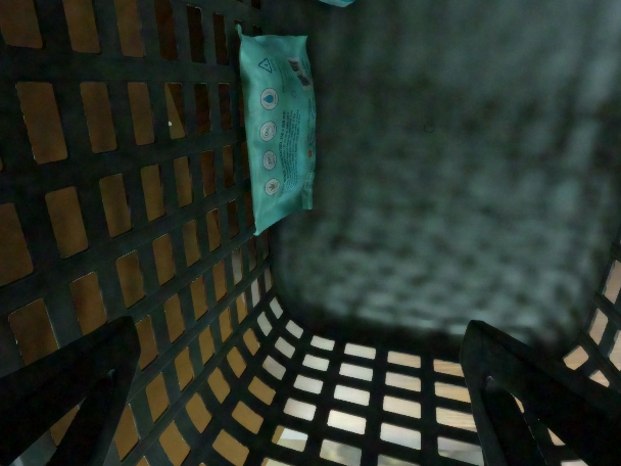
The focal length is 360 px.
Does pixel <598, 306> or the teal wipes pack @ <267, 66> sit farther from the camera?

pixel <598, 306>

The teal wipes pack @ <267, 66> is how far from the dark grey plastic basket @ <469, 194>? Use inches.

6.5

Please report how much more distance separates the camera from pixel <359, 8> than from pixel <73, 374>. Use inches.

6.7

Estimate the camera's range to the dark grey plastic basket @ <469, 194>. Use inches.

10.5

